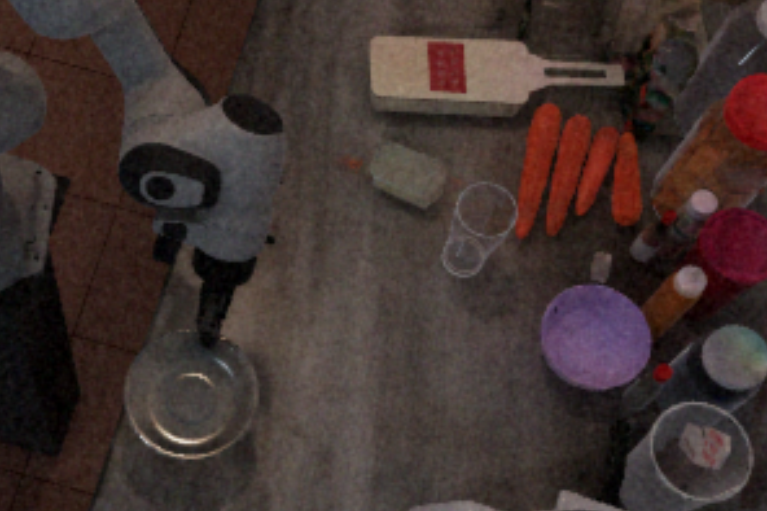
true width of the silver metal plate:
0.5 feet
